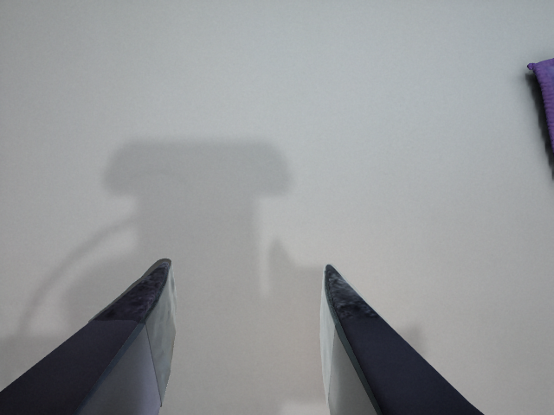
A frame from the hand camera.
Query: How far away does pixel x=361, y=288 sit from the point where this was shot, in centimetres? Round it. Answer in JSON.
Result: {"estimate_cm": 20}
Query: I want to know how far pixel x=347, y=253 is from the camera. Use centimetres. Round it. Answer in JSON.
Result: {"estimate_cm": 20}
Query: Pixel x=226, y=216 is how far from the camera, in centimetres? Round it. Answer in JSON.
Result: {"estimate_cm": 20}
